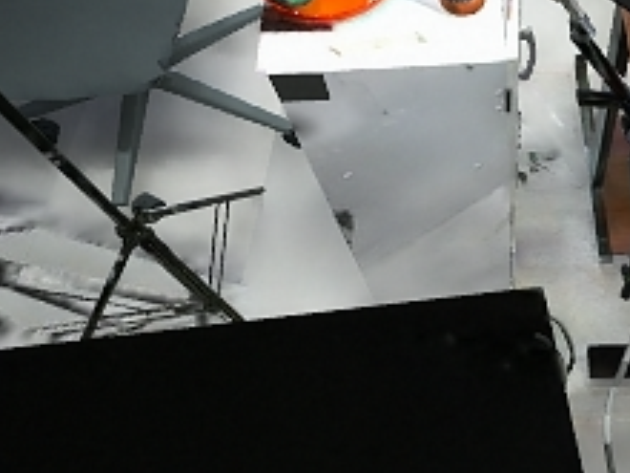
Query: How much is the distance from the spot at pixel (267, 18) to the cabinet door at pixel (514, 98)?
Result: 0.32 m
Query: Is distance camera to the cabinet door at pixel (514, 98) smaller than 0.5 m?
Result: No
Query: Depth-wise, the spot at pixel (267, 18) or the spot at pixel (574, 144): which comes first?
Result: The spot at pixel (267, 18)
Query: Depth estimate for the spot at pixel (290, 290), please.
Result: 1.67 m
